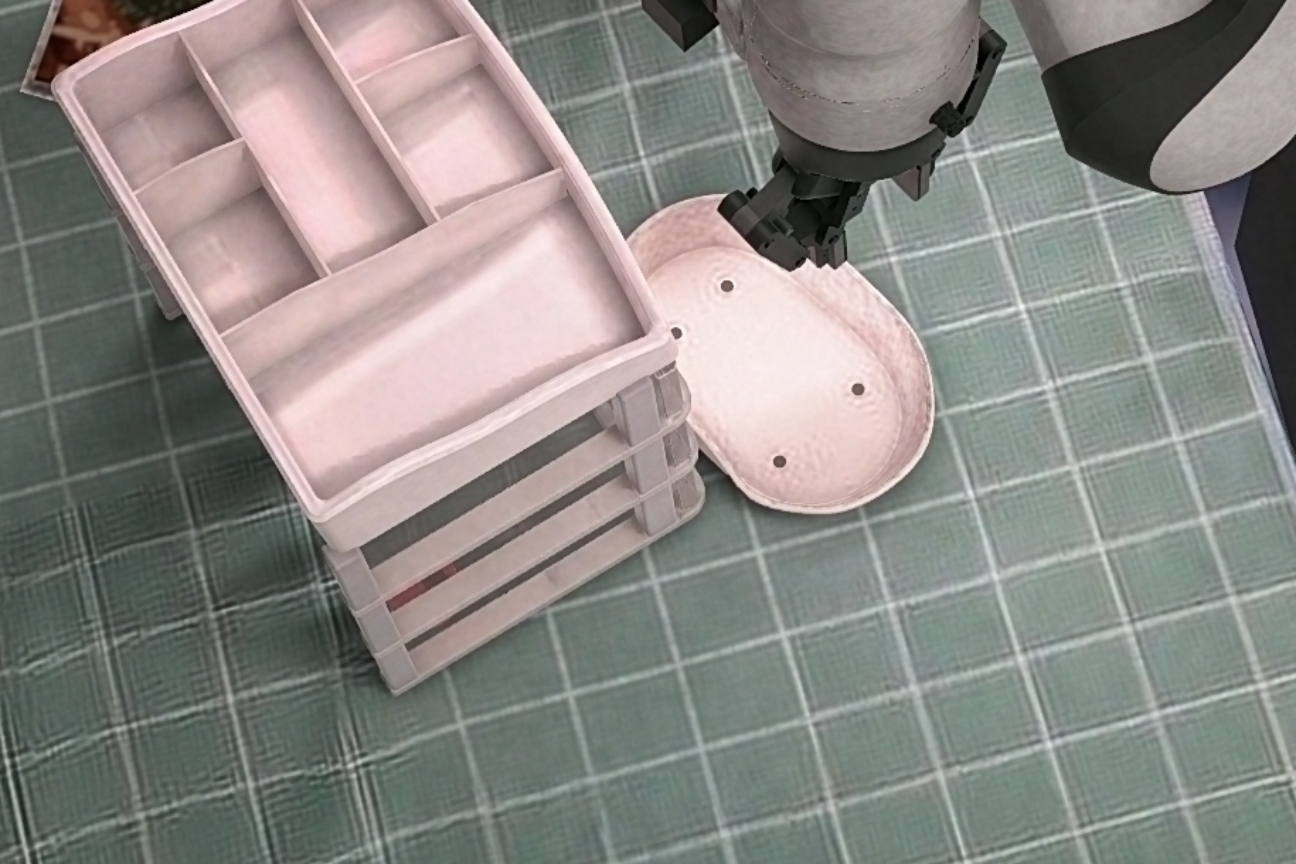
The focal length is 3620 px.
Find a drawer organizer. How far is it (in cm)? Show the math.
Location: (436, 415)
Opposite edges: (226, 385), (584, 171)
Apparent size = √((584 − 226)² + (385 − 171)²) = 417 px
Real size ≈ 16.2 cm
Depth = focal length × real size / apparent size = 3620 × 16.2 / 417 = 140.6 cm
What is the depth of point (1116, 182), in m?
1.64
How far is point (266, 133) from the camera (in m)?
1.45
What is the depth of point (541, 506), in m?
1.45
